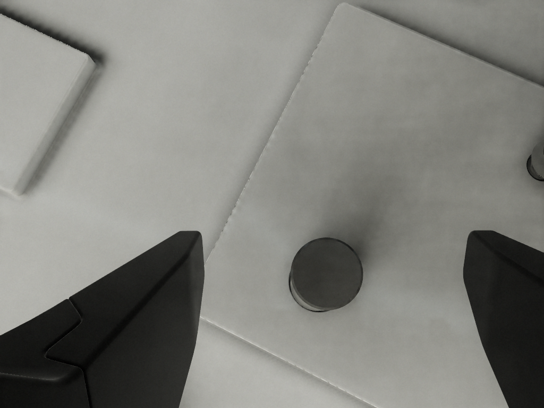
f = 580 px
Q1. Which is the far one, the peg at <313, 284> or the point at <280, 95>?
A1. The point at <280, 95>

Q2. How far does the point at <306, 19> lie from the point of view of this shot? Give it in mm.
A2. Roughly 192 mm

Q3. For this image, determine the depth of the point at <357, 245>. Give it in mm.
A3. Roughly 164 mm

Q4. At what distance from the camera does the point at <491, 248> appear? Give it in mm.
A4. Roughly 95 mm

